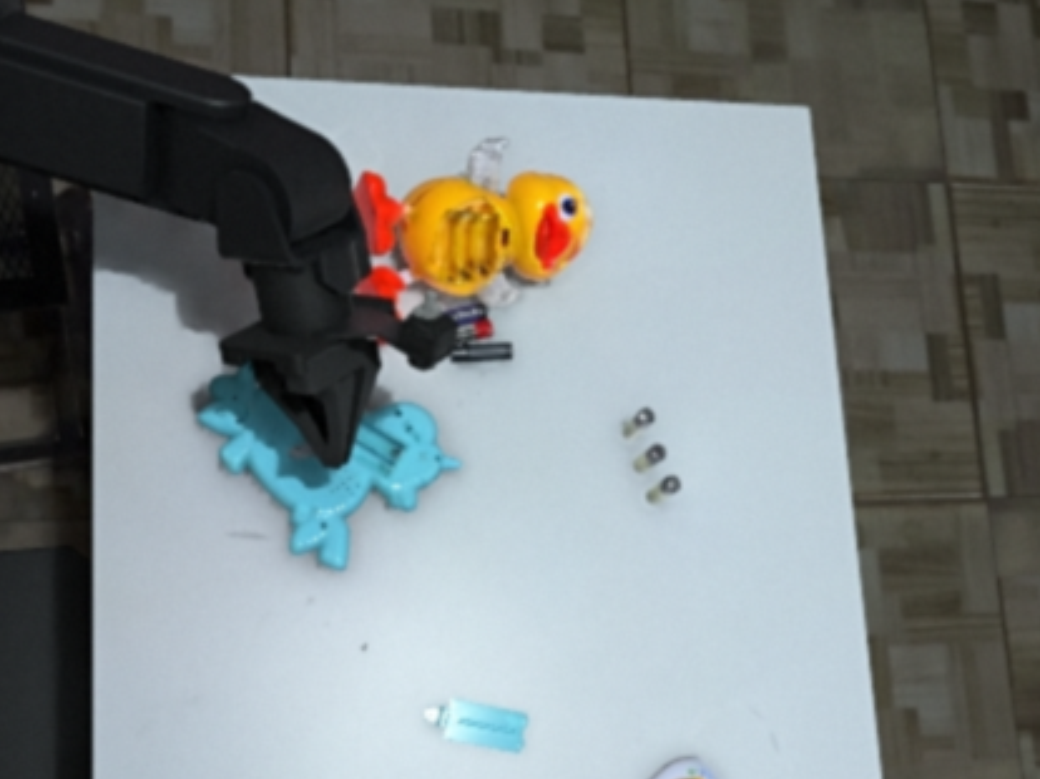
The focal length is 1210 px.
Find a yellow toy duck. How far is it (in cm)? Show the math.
Location: (445, 245)
Edge pixels: (469, 153), (476, 293)
Size in pixels = √((476 - 469)² + (293 - 153)²) = 140 px
Real size ≈ 10.2 cm
Distance = focal length · real size / size in pixels = 1210 · 10.2 / 140 = 88.2 cm
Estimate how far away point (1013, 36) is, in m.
2.261
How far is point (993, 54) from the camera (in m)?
2.244
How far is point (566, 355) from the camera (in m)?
0.972
